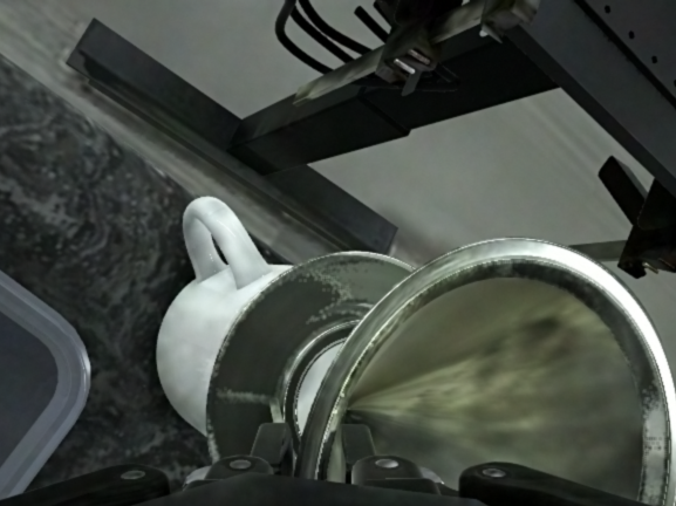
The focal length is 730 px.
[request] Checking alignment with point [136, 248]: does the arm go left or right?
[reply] Left for point [136, 248].
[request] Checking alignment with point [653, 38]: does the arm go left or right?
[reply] Right for point [653, 38].
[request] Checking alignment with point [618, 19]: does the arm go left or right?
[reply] Right for point [618, 19].
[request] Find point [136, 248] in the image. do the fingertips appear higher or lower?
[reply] The fingertips are lower in the image.
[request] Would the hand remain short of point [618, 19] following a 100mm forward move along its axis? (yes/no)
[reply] yes
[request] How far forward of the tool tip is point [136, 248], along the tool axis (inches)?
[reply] Around 5.3in forward.
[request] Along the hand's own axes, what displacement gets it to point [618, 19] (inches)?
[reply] It's 7.6in right, 8.0in up and 11.9in forward.
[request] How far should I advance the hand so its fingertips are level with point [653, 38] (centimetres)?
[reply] 31.6cm more.
